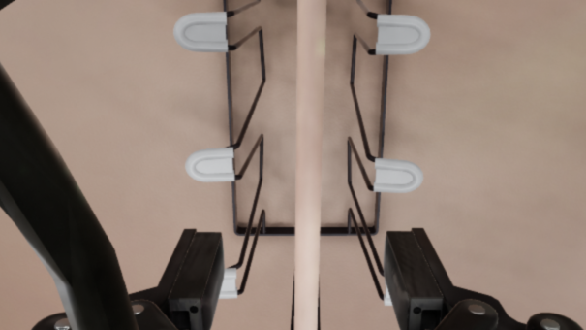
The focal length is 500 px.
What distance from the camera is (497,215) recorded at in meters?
0.461

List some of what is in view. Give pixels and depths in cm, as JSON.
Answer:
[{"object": "cup holder", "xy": [309, 34], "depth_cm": 23.2}]

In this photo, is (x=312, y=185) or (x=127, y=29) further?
(x=127, y=29)

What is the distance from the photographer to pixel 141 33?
0.408m

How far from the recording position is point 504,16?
1.318 ft

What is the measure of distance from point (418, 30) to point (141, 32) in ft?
0.815

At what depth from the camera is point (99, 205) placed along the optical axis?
18.10 inches

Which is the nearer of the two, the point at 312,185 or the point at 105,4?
the point at 312,185

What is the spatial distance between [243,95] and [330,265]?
0.182 metres

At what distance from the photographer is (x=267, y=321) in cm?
50.1

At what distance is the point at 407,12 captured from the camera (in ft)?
1.316

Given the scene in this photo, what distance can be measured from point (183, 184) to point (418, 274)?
318 mm

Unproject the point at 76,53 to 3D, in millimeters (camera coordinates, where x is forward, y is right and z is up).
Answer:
(414, -179, 92)

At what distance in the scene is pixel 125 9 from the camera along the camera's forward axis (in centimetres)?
40.2

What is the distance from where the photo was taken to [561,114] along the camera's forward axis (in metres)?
0.428

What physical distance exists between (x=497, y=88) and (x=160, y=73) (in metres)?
0.284

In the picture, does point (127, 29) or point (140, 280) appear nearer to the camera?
point (127, 29)

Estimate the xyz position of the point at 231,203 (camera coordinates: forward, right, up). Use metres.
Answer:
(0.458, -0.057, -0.035)
